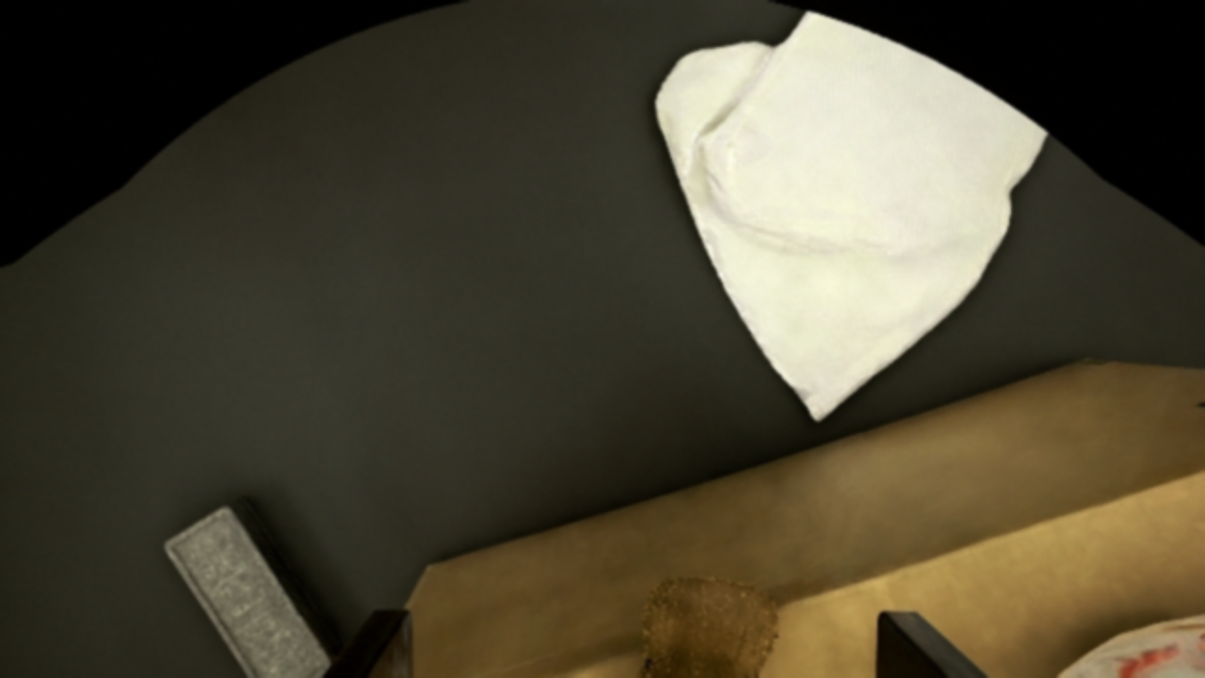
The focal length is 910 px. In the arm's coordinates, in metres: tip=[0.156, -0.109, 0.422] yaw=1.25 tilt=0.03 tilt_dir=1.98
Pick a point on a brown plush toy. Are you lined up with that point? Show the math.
Brown plush toy: pixel (723, 616)
Where the gripper would land: (601, 410)
Error right in the picture ≈ 0.037 m
Error up in the picture ≈ -0.042 m
Picture right, in the arm's axes = (cos(yaw), sin(yaw)) = (cos(1.25), sin(1.25)) = (0.315, 0.949)
Picture up, in the arm's axes = (-sin(yaw), cos(yaw)) = (-0.949, 0.315)
Move = error right × picture right + error up × picture up = 0.037 × (0.315, 0.949) + (-0.042) × (-0.949, 0.315) = (0.052, 0.022) m
New position = tip + move = (0.156, -0.109) + (0.052, 0.022) = (0.208, -0.087) m
Length of the move = √(0.052² + 0.022²) = 0.056 m
Lined up (within 0.02 m)? 0.056 ≥ 0.02, so no
